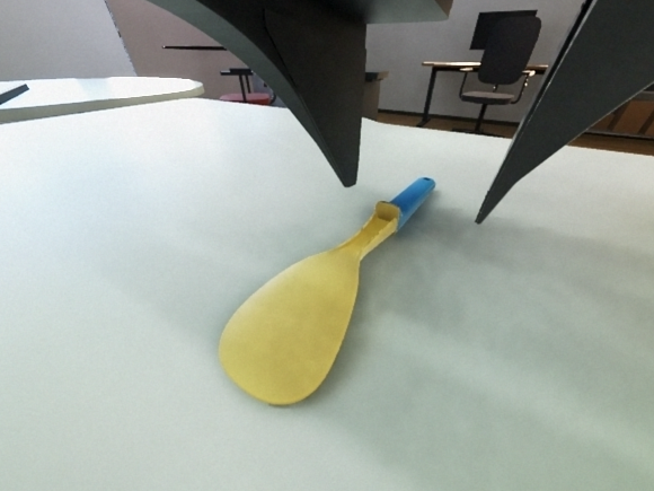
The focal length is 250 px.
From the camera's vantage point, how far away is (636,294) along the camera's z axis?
101 mm

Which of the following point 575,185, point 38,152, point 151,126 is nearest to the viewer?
point 575,185

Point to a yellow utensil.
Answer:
(268, 326)

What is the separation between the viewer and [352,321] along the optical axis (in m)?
0.095

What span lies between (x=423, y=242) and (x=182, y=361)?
120 millimetres

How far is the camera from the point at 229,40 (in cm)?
8.5

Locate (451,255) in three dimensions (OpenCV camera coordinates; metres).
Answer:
(0.065, 0.006, 0.125)

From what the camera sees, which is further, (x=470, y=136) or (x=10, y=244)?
(x=470, y=136)

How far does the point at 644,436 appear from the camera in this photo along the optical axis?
6.2 cm

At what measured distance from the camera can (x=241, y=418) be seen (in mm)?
70

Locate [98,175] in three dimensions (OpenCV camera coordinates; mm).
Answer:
(-187, -56, 217)

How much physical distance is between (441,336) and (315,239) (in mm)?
78

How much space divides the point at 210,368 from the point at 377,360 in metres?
0.055

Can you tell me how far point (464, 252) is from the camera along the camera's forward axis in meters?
0.126

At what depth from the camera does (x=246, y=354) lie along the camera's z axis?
7.9 centimetres

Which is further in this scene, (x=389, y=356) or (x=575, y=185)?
(x=575, y=185)

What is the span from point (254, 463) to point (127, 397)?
1.74 inches

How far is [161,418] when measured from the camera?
0.071 m
